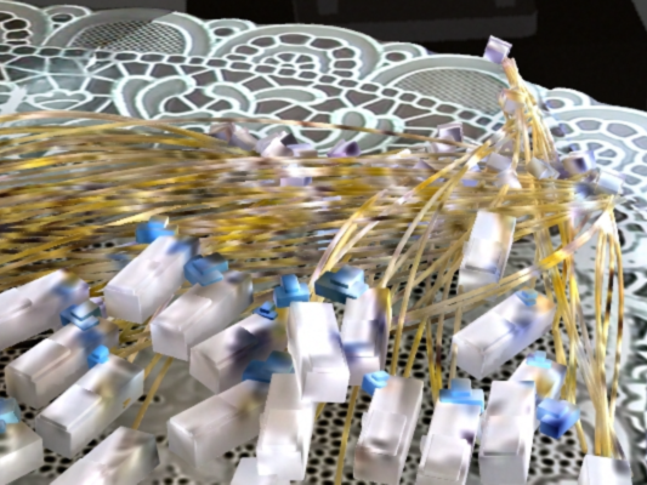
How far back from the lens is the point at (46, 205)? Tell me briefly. Its depth is about 54.5 cm.
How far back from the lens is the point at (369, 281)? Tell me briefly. Its depth is about 52.6 cm.
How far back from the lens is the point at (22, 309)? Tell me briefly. Its depth is about 49.3 cm.
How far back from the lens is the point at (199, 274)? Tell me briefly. Its depth is about 49.7 cm.
